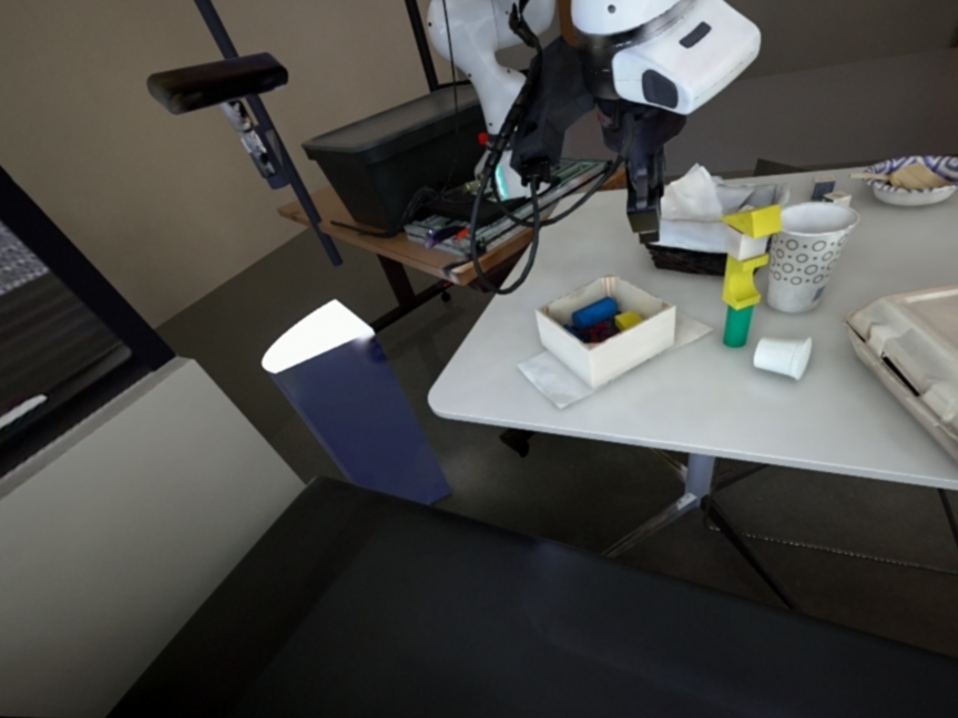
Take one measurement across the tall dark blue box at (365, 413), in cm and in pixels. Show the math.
Real size: about 25.5 cm
Endpoints: (322, 446), (401, 388)
Size in pixels = sqrt((401 - 322)^2 + (446 - 388)^2) = 98 px
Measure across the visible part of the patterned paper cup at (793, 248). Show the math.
Real size: about 8.2 cm
Endpoints: (771, 237), (833, 268)
Size in pixels = sqrt((833 - 771)^2 + (268 - 237)^2) = 69 px
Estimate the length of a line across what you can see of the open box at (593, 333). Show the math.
Real size: about 15.9 cm
Endpoints: (553, 354), (663, 299)
Size in pixels = sqrt((663 - 553)^2 + (354 - 299)^2) = 123 px
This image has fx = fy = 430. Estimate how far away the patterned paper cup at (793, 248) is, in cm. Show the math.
Distance from the camera = focal length * real size / size in pixels = 430 * 8.2 / 69 = 51.1 cm
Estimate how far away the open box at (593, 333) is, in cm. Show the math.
Distance from the camera = focal length * real size / size in pixels = 430 * 15.9 / 123 = 55.6 cm
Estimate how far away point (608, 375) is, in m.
0.544
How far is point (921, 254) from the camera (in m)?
0.601
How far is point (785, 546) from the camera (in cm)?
105.9
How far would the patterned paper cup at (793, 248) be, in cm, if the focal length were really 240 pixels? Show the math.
Distance from the camera = focal length * real size / size in pixels = 240 * 8.2 / 69 = 28.5 cm
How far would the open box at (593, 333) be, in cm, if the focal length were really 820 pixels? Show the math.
Distance from the camera = focal length * real size / size in pixels = 820 * 15.9 / 123 = 106.0 cm
